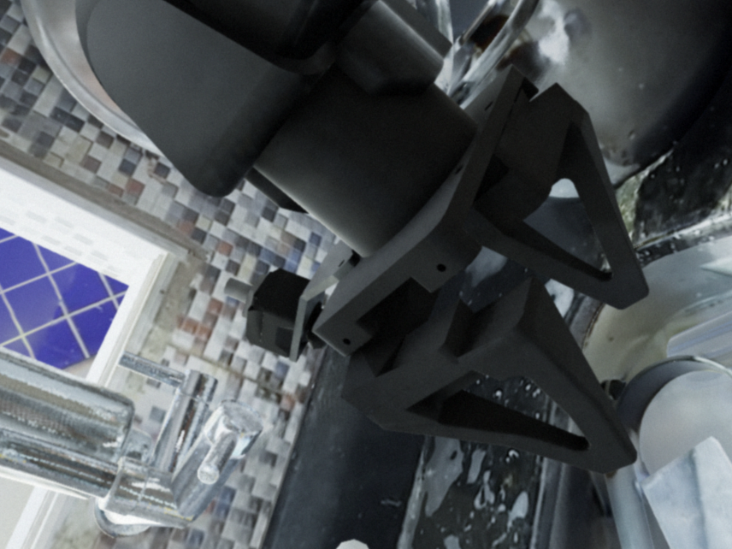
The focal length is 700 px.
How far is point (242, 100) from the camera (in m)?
0.184
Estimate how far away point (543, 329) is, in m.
0.176
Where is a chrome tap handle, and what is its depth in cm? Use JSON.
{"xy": [221, 429], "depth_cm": 33.3}
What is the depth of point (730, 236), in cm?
44.9
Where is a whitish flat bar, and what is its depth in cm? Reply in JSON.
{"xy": [690, 488], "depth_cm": 44.2}
